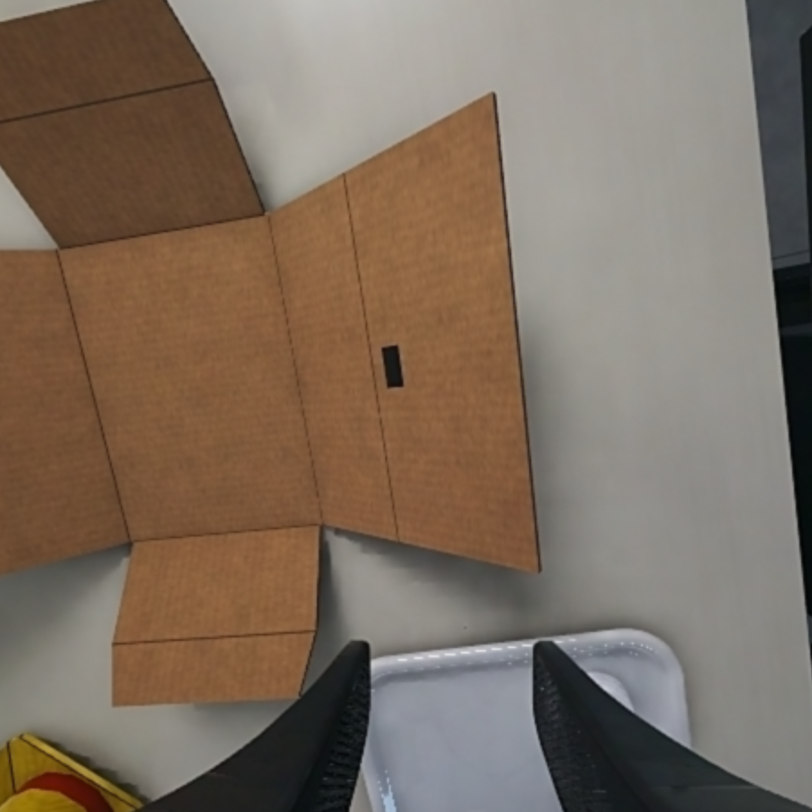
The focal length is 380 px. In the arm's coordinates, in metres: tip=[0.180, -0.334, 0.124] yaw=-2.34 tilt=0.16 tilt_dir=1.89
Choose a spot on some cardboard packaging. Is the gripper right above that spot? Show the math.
Cardboard packaging: at (99, 429)
Going straight down, the gripper lands at: (457, 516)
Gap right in the picture ≈ -0.213 m
Gap up in the picture ≈ 0.049 m
Picture right, in the arm's axes = (cos(yaw), sin(yaw)) = (cos(-2.34), sin(-2.34)) = (-0.696, -0.718)
Picture up, in the arm's axes = (-sin(yaw), cos(yaw)) = (0.718, -0.696)
Move = gap right · picture right + gap up · picture up = -0.213 · (-0.696, -0.718) + 0.049 · (0.718, -0.696) = (0.183, 0.119) m
Goal = tip + move = (0.180, -0.334) + (0.183, 0.119) = (0.363, -0.215) m
Distance to move = √(0.183² + 0.119²) = 0.218 m
Lined up (within 0.02 m)? 0.218 ≥ 0.02, so no
